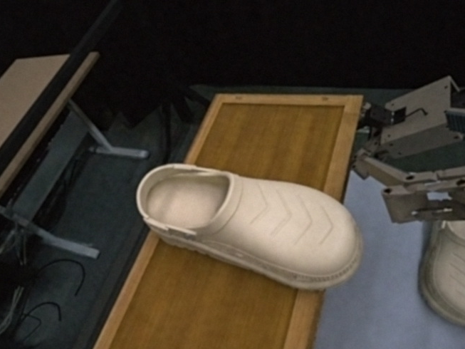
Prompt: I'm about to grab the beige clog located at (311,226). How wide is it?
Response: 10.2 centimetres wide.

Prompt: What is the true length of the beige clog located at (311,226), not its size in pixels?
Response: around 25.3 centimetres

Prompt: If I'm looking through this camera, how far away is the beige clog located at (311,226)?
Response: That's 28.8 centimetres.

